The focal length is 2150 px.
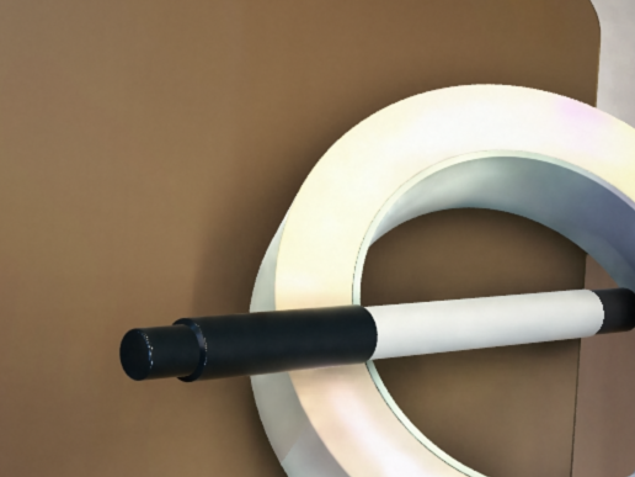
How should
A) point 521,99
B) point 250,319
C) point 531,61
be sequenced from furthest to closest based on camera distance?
point 531,61 > point 521,99 > point 250,319

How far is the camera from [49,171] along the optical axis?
0.47 m

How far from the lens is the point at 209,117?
1.580ft

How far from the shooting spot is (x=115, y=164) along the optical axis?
470 mm

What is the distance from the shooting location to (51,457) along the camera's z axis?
1.431 ft

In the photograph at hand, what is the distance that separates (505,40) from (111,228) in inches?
4.40

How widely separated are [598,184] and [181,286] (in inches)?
3.69

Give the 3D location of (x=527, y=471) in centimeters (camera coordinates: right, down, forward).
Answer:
(4.5, 5.0, 46.3)

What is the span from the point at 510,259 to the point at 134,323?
89 mm

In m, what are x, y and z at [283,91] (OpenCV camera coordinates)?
(-0.008, -0.033, 0.490)

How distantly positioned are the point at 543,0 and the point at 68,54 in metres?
0.12

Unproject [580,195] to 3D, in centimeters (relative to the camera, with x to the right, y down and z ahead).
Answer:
(5.8, -1.0, 47.7)

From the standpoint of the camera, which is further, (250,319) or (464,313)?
(464,313)

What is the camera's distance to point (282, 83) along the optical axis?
0.49 meters

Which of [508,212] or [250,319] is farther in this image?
[508,212]

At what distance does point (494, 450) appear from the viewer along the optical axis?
1.521 ft

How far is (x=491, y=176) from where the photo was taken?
0.48 metres

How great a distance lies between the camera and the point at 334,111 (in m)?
0.49

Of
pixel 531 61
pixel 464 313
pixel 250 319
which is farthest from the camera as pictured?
pixel 531 61

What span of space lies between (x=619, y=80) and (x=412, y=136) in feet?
3.77

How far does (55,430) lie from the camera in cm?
43.9

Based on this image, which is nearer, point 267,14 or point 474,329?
point 474,329

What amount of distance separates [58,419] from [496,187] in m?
0.11
